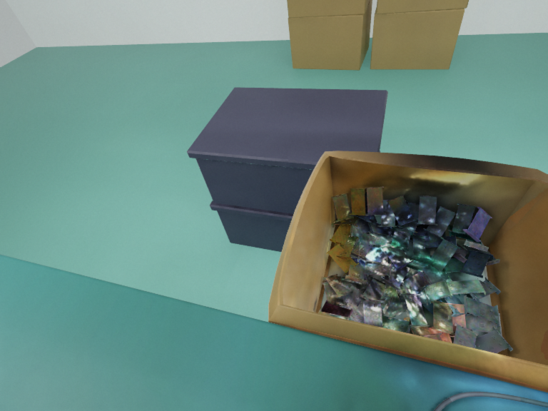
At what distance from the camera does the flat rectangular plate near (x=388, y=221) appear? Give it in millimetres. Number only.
743
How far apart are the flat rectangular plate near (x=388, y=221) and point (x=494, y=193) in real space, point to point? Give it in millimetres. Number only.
216
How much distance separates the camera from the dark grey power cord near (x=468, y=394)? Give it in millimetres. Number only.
339
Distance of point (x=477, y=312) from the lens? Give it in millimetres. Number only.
620
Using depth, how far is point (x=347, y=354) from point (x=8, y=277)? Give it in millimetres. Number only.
571
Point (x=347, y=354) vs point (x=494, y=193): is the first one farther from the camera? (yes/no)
No
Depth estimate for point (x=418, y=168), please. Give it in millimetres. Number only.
664
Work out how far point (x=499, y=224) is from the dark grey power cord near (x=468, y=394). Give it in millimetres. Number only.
501
